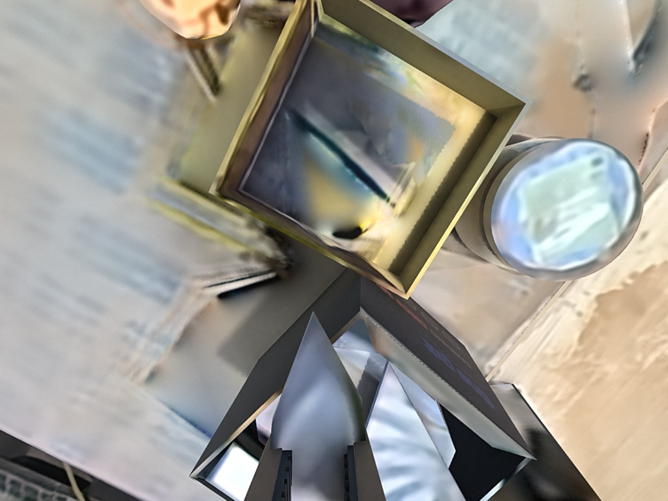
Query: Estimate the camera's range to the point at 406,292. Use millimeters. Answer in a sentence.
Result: The range from the camera to the point at 406,292 is 199 mm.
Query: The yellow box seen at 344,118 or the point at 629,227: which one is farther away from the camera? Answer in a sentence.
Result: Comparing how far the yellow box seen at 344,118 and the point at 629,227 are from the camera, the farther is the yellow box seen at 344,118.
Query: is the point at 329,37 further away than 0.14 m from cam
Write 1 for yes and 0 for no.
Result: 1
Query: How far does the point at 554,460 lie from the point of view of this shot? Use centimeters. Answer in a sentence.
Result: From the viewpoint of this photo, the point at 554,460 is 19.3 cm away.
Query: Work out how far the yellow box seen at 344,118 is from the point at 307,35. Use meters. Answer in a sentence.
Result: The Euclidean distance from the yellow box seen at 344,118 to the point at 307,35 measures 0.053 m.
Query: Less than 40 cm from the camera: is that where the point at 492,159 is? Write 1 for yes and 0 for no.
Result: 1
